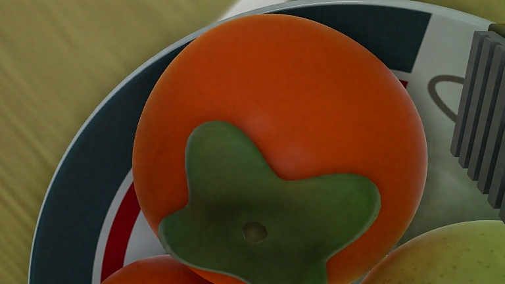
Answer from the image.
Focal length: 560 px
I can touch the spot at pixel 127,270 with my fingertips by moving 3.1 centimeters to the left, 6.8 centimeters down and 2.8 centimeters forward.
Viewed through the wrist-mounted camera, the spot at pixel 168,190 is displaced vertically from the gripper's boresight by 3.1 centimeters down.
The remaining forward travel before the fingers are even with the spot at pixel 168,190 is 0.8 centimeters.
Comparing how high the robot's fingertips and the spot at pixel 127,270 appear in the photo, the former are higher.
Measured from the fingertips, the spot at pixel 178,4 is 8.8 centimeters away.
